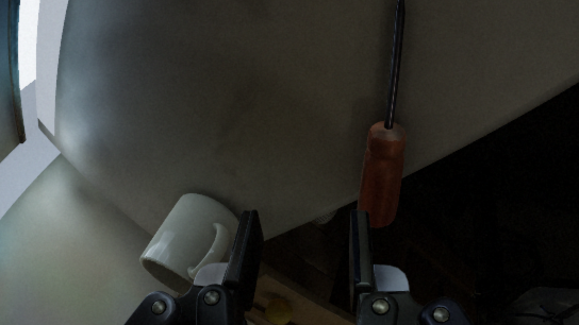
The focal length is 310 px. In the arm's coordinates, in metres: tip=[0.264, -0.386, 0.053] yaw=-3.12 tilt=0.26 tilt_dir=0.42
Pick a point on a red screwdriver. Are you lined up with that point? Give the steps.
Red screwdriver: pixel (384, 202)
Spot straight below the gripper: (351, 100)
Error right in the image ≈ 0.035 m
Error up in the image ≈ -0.063 m
Image right, in the arm's axes = (cos(yaw), sin(yaw)) = (cos(-3.12), sin(-3.12)) = (-1.000, -0.022)
Image up, in the arm's axes = (-sin(yaw), cos(yaw)) = (0.022, -1.000)
Move = error right × image right + error up × image up = 0.035 × (-1.000, -0.022) + (-0.063) × (0.022, -1.000) = (-0.036, 0.062) m
Target = tip + move = (0.264, -0.386) + (-0.036, 0.062) = (0.228, -0.324) m
Length of the move = √((-0.036)² + 0.062²) = 0.072 m
Lined up (within 0.02 m)? 0.072 ≥ 0.02, so no
